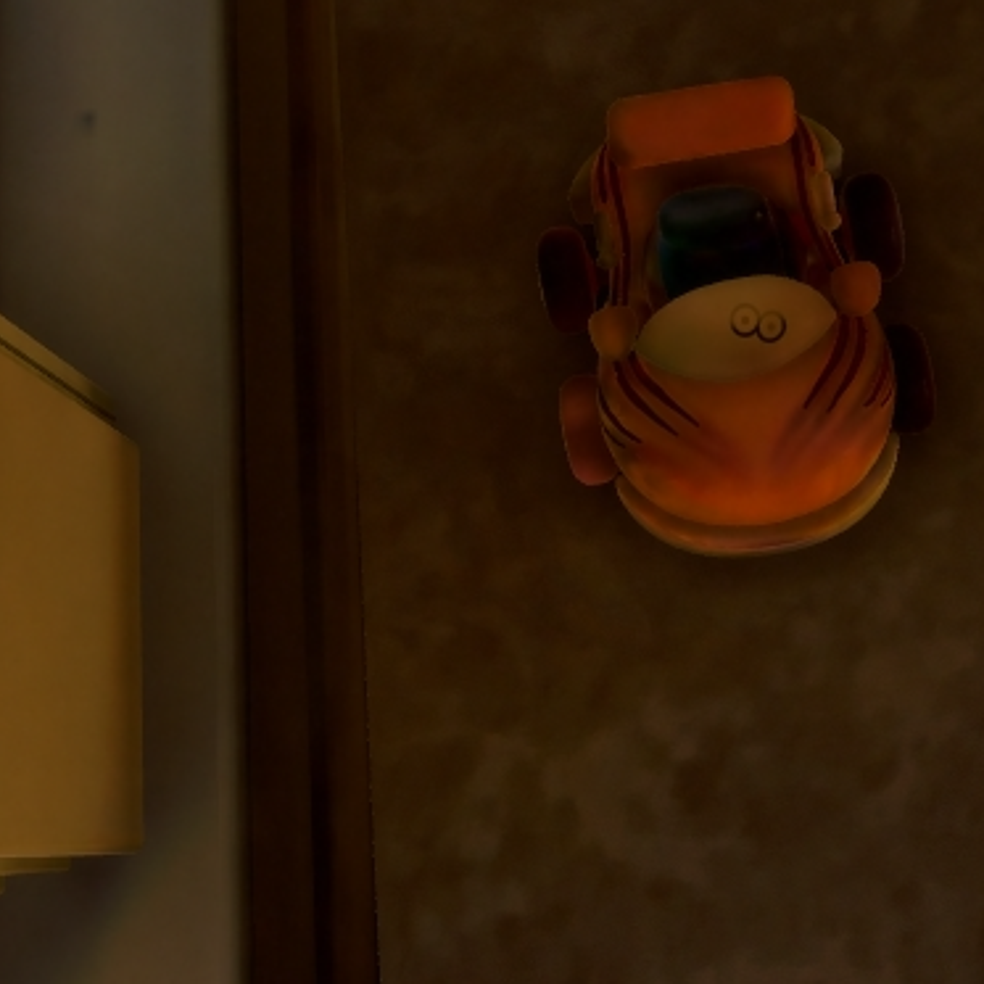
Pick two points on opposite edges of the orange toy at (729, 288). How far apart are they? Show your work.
Actual span ≈ 12.1 cm
Endpoints: (698, 87), (771, 553)
Span in the image = √((771 - 698)² + (553 - 87)²) = 472 px
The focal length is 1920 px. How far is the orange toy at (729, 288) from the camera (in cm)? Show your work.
Depth = focal length · actual span / span in the image = 1920 · 12.1 / 472 = 49.2 cm
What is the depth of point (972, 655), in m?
0.508
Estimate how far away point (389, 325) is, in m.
0.561
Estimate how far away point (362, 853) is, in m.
1.024
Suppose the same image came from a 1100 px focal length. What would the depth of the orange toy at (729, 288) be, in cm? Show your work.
Depth = focal length · actual span / span in the image = 1100 · 12.1 / 472 = 28.2 cm
